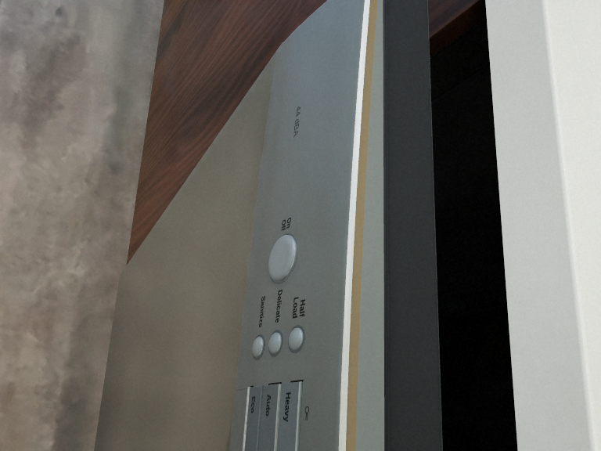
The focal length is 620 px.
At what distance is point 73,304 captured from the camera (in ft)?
3.188

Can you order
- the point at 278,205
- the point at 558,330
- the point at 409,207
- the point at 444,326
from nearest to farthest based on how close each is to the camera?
the point at 558,330 → the point at 409,207 → the point at 278,205 → the point at 444,326

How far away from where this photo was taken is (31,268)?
0.954 metres

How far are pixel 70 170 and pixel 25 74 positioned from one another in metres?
0.176

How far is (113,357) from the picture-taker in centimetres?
81.7

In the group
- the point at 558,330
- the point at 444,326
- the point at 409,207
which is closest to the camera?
the point at 558,330

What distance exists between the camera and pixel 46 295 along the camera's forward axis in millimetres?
954

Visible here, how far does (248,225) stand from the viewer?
375mm

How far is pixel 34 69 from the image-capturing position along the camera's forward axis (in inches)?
41.03

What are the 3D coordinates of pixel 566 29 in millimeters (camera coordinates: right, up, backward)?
(128, 94, -299)

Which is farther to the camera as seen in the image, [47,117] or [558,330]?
[47,117]

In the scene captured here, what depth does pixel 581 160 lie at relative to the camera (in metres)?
0.275

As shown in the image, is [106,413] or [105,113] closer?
[106,413]

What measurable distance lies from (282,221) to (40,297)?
75.5 cm

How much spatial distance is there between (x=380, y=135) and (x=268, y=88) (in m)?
0.127

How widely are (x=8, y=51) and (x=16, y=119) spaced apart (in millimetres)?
121

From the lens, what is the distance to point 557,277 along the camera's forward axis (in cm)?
25.8

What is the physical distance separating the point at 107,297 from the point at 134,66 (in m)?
0.430

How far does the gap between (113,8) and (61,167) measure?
1.106 ft

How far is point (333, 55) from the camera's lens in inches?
12.39

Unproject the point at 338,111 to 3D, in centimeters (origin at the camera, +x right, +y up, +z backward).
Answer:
(1.8, 5.4, -29.5)

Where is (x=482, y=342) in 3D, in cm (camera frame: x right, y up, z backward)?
(30.3, -19.5, -104.0)

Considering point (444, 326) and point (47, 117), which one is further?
point (444, 326)
